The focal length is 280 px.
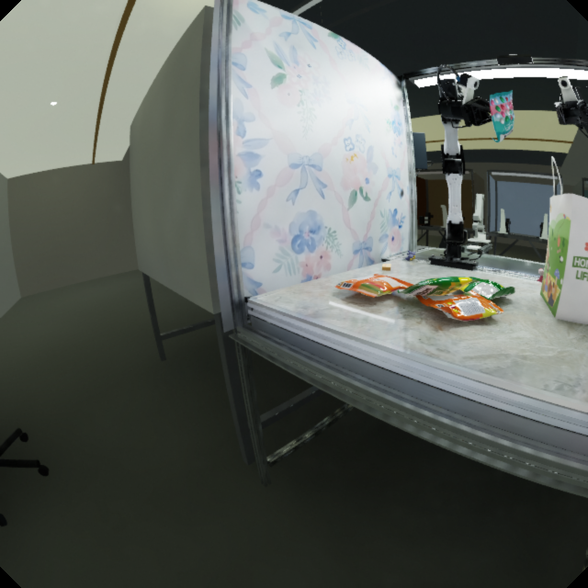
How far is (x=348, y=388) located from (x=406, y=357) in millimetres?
121

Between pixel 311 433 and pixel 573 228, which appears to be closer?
pixel 573 228

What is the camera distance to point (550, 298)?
0.45 meters

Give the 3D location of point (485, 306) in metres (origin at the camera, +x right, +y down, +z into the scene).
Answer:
(0.371, 0.024, 0.447)

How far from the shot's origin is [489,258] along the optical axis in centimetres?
111.6

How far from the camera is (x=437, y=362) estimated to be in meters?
0.34

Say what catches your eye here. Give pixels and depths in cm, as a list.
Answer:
- teal blue snack bag [502,100]: 43.1 cm
- orange snack bag [480,306]: 44.8 cm

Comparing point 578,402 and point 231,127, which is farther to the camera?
point 231,127

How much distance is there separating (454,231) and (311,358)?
752mm

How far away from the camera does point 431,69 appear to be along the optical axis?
92.0 centimetres

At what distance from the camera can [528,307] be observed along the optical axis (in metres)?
0.49

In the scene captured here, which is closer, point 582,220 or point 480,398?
point 480,398

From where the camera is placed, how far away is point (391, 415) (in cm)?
37.6

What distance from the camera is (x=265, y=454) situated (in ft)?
2.75

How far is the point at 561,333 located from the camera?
0.35 m

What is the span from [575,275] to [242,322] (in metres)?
0.81

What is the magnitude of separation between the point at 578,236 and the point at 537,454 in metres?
0.45

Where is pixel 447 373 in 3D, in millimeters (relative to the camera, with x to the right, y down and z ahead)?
(209, 108, 324)
